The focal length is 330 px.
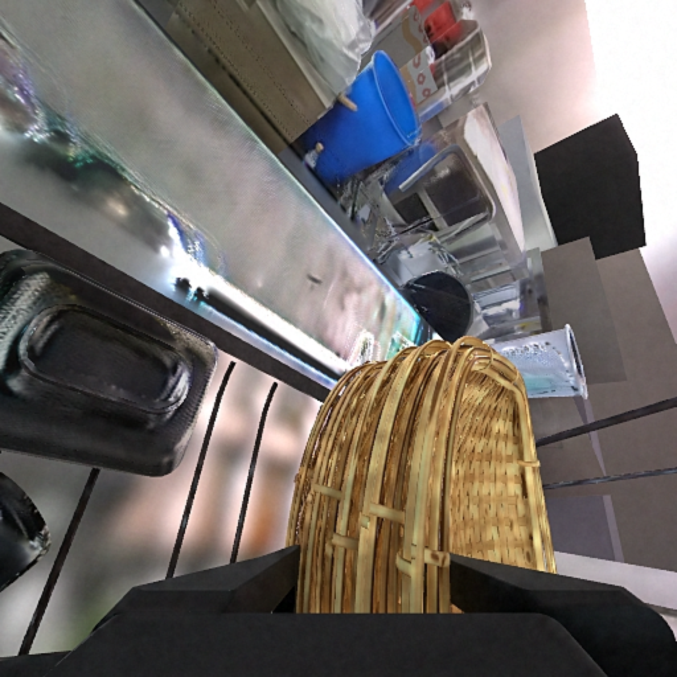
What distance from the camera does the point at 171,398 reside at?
0.13 metres

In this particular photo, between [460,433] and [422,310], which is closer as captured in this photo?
[460,433]

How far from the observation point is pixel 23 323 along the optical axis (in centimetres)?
10.3

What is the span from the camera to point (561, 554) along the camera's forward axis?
0.95 m

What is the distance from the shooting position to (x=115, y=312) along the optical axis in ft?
0.41

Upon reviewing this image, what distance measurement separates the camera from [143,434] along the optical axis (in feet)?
0.40

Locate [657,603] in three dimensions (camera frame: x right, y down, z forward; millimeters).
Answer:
(565, 469, 580)

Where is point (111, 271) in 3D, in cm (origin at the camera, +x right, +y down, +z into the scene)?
(-12.1, -3.6, 17.5)

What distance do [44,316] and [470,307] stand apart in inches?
48.29

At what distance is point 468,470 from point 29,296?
0.668ft

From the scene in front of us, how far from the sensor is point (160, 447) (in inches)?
5.06

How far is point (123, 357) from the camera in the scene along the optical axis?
122 millimetres

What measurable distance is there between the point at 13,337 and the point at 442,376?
0.432 feet

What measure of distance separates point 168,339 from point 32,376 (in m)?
0.04

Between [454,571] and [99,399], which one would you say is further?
[99,399]

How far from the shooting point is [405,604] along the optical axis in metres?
0.07

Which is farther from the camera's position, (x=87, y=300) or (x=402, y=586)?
(x=87, y=300)

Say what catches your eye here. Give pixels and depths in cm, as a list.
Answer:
- black rectangular dish [83, 393]: 11.1 cm
